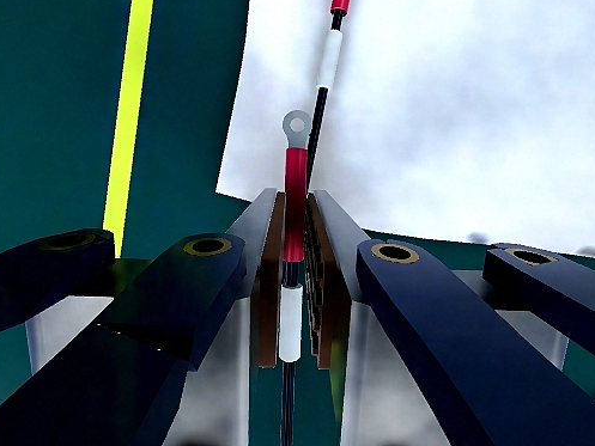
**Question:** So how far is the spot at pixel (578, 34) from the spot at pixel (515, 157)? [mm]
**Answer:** 60

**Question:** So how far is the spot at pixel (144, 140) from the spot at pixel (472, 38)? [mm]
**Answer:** 160

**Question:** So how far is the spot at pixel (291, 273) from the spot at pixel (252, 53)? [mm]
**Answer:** 99

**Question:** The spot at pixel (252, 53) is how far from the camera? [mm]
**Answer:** 120

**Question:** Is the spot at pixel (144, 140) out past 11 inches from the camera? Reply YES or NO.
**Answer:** NO

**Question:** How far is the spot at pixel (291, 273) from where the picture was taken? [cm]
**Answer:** 10.3

